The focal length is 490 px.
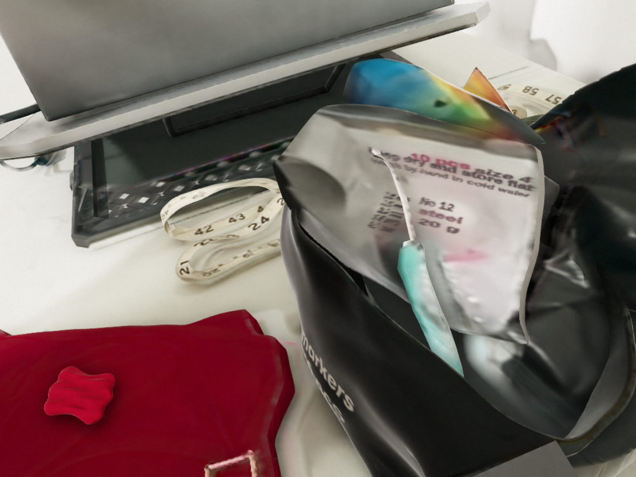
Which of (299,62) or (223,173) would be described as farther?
(223,173)

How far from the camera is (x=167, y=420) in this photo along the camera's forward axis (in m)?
0.234

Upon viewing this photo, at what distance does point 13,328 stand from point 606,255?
0.338 metres

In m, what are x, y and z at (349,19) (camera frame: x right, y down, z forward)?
(0.026, -0.179, 0.392)

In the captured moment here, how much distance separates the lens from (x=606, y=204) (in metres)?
0.197

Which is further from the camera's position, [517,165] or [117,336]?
[117,336]

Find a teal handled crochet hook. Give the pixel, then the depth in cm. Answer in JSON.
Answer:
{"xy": [440, 338], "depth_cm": 17.6}

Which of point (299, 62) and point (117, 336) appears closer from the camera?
point (117, 336)

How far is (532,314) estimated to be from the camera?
18.5cm

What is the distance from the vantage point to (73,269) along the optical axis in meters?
0.353

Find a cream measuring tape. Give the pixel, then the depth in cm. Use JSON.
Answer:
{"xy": [274, 205], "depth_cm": 35.9}

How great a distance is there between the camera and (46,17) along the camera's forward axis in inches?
12.07

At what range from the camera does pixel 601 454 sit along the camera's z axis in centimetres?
16.1

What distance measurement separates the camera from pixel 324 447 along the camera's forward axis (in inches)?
9.17

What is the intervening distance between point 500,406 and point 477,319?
0.105 ft

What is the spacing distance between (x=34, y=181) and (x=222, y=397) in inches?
13.52

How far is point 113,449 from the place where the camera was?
9.02 inches

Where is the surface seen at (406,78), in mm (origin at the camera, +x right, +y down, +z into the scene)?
(35, -64, 193)

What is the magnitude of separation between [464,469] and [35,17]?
346 millimetres
